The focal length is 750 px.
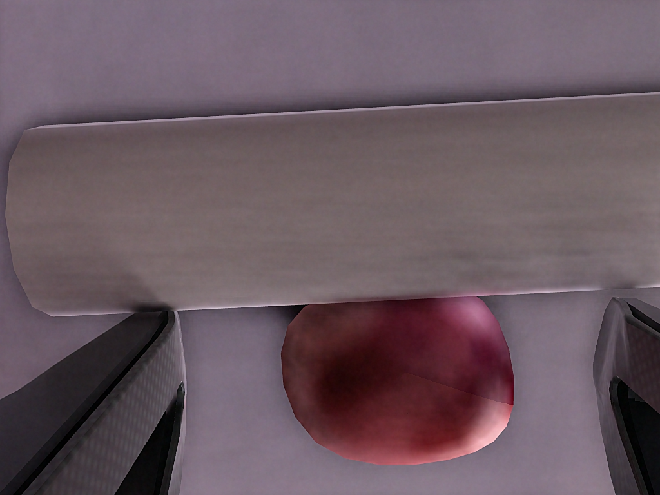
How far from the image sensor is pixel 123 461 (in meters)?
0.07

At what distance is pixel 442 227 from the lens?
0.291 feet

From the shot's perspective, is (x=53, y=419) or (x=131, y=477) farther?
(x=131, y=477)

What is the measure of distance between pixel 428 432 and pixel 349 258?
26 millimetres

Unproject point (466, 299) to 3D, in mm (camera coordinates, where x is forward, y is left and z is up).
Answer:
(104, -19, -7)

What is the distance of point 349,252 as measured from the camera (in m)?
0.09

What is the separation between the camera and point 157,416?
85mm

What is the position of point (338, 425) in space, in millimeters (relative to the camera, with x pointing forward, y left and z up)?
(100, -1, -24)

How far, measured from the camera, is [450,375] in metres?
0.10

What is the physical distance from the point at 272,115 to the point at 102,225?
0.085 feet

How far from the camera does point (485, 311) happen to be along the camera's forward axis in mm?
105

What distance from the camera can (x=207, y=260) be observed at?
3.54 inches

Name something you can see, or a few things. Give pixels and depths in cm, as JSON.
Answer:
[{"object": "grey tube", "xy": [540, 177], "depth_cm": 8.8}]

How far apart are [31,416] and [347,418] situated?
4.3 cm

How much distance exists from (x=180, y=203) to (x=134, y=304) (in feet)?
0.05

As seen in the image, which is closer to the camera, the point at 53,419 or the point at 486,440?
the point at 53,419

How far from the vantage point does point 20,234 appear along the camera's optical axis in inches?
3.52
